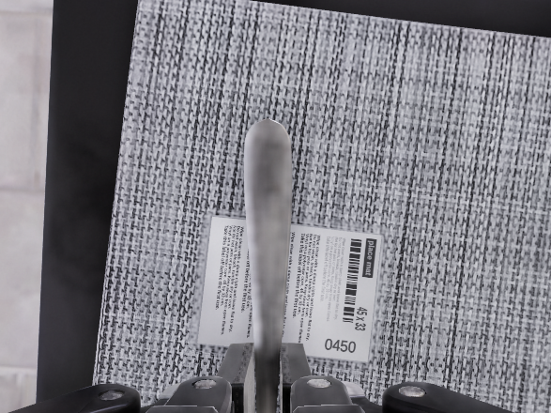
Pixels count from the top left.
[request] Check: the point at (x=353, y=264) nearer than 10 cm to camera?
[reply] No.
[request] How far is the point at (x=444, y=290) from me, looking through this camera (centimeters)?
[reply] Around 18.9 cm.
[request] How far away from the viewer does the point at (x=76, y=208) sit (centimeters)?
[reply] Around 19.3 cm.
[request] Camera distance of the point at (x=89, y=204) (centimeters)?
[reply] Around 19.3 cm.
